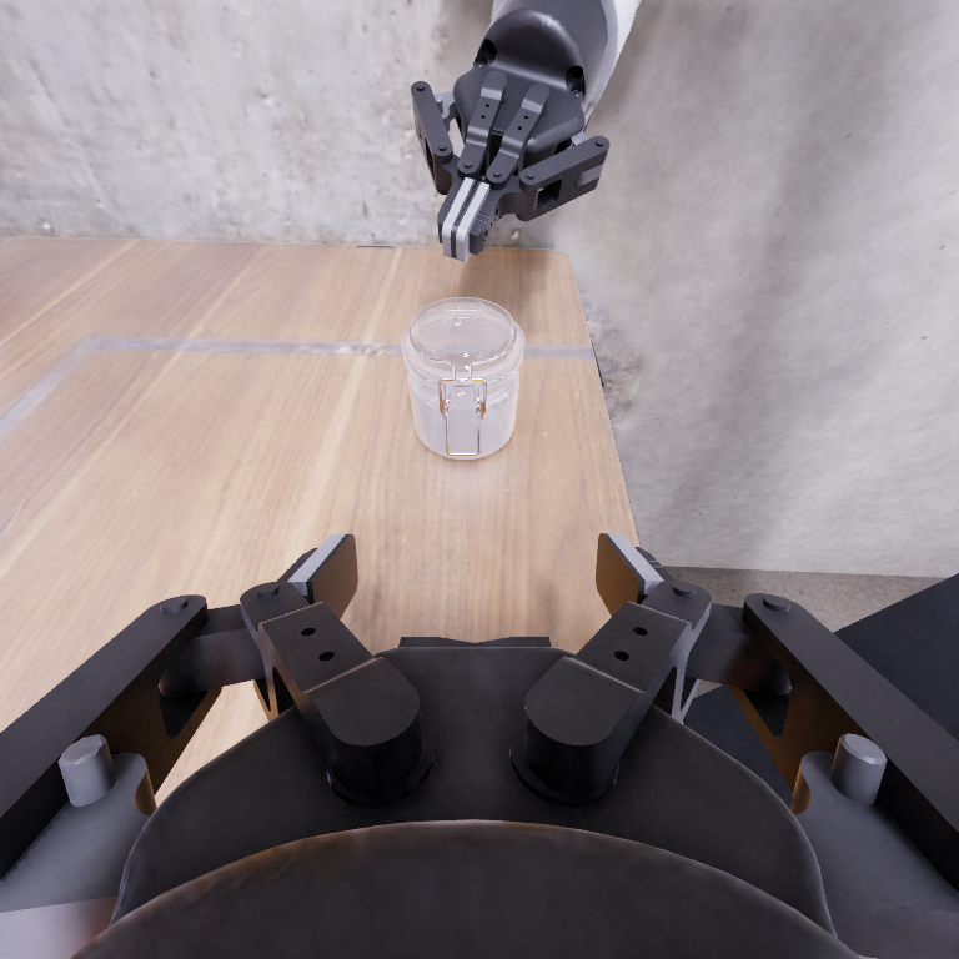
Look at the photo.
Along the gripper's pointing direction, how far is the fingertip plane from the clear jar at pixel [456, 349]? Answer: 11.6cm
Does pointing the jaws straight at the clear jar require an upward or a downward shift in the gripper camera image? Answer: up
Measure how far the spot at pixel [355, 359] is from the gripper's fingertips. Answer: 29.4cm
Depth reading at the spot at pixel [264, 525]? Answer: 27.2cm
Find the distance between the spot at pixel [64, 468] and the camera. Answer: 29.9cm
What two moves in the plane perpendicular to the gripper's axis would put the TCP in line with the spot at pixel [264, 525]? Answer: left by 14.1cm, down by 3.3cm
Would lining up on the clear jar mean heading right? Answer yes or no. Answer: no
